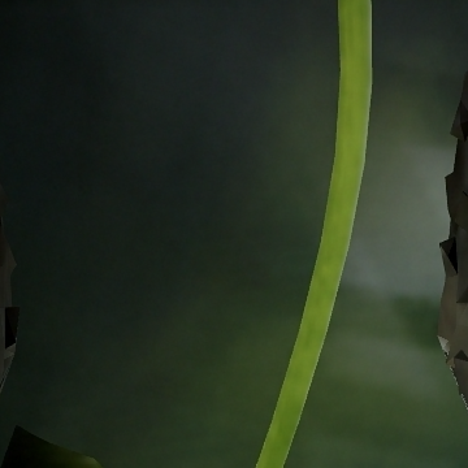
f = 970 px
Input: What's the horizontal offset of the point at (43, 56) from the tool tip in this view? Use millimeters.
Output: 55 millimeters to the left.
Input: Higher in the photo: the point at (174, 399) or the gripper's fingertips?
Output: The gripper's fingertips.
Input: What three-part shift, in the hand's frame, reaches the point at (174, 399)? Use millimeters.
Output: 16 millimeters to the left, then 155 millimeters down, then 204 millimeters forward.
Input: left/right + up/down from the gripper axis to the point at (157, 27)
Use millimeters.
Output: 19 millimeters to the left, then 32 millimeters down.
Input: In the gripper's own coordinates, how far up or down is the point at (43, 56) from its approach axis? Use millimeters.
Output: 42 millimeters down.
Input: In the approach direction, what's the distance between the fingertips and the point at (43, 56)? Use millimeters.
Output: 226 millimeters.
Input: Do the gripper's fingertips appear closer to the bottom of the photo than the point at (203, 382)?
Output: No.
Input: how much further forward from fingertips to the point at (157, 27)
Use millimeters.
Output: 220 millimeters.
